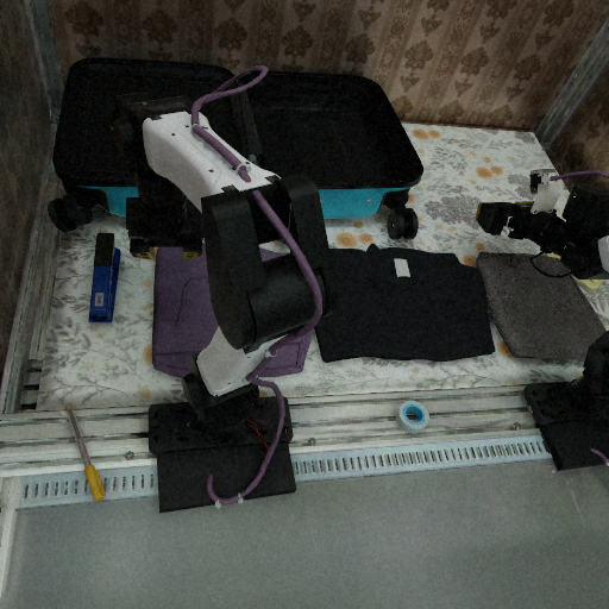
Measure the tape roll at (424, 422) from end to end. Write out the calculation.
Physical span ≈ 4.8 cm
Opposite edges: (399, 407), (425, 426)
Span in the image = √((425 - 399)² + (426 - 407)²) = 32 px
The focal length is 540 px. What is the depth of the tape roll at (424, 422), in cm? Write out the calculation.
Distance = focal length × physical span / span in the image = 540 × 4.8 / 32 = 81.0 cm
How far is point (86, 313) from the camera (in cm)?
84.4
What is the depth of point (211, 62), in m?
1.149
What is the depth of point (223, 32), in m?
1.101
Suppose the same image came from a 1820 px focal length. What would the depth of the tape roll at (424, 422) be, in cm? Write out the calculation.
Distance = focal length × physical span / span in the image = 1820 × 4.8 / 32 = 273.0 cm
